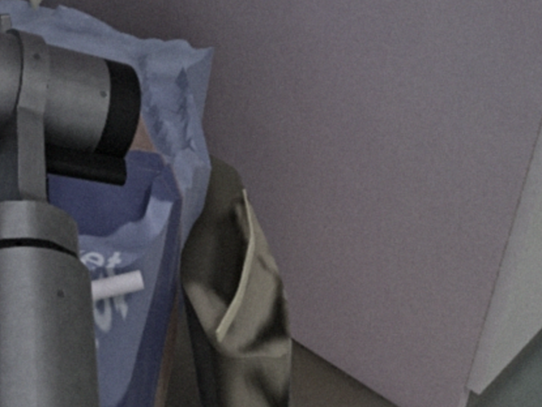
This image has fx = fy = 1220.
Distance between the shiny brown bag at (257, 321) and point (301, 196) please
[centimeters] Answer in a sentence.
A straight line from the shiny brown bag at (257, 321) to point (301, 196) would be 24.3 cm long.

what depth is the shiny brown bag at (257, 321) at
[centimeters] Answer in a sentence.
The estimated depth of the shiny brown bag at (257, 321) from the camera is 83.6 cm.

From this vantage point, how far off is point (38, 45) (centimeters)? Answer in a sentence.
Point (38, 45) has a depth from the camera of 55.6 cm.

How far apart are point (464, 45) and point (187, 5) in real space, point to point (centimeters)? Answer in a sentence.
The direct distance between point (464, 45) and point (187, 5) works out to 27.4 cm.

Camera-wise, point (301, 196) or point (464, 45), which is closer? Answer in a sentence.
Of point (464, 45) and point (301, 196), the one nearer the lens is point (464, 45).

